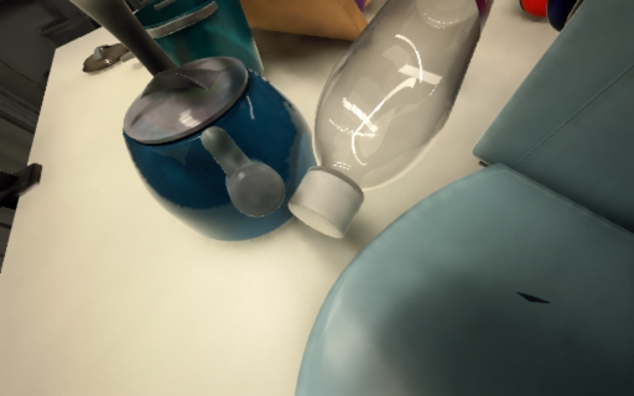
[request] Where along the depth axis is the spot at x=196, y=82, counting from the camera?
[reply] 3.5 inches
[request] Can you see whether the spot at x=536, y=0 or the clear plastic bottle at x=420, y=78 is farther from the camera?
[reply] the spot at x=536, y=0
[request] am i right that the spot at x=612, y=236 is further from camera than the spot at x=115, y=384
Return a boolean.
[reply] false
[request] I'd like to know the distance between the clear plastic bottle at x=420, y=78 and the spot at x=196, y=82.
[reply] 4.1 inches
